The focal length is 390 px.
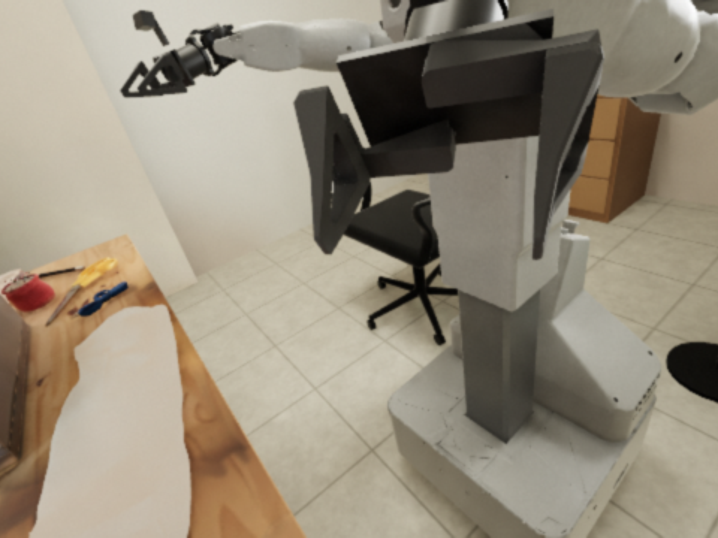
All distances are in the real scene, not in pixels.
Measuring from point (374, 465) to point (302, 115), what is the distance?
122.1 cm

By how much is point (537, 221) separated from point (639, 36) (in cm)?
32.2

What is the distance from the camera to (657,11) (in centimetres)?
33.7

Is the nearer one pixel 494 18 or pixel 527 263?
pixel 494 18

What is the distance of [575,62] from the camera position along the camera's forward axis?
14.8 cm

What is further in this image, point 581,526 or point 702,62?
point 581,526

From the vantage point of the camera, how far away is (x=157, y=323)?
0.673 m

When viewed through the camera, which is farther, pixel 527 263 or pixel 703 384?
pixel 703 384

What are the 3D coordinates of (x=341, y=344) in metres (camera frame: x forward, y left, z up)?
(1.702, 0.078, -0.333)

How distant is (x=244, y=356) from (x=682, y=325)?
1759 mm

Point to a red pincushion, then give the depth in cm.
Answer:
(36, 298), 80.3 cm

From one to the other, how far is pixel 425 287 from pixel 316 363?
0.589 metres

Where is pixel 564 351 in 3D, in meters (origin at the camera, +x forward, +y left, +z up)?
(0.890, -0.470, -0.191)

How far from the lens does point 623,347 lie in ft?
2.976

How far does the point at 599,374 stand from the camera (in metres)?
0.855

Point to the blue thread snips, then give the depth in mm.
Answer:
(111,293), 782 mm

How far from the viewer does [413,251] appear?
4.386ft

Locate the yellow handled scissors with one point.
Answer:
(71,293)

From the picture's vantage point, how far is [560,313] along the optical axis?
3.038 feet

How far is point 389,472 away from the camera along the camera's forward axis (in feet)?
3.838

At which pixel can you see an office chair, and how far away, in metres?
(415, 233), 1.441 metres
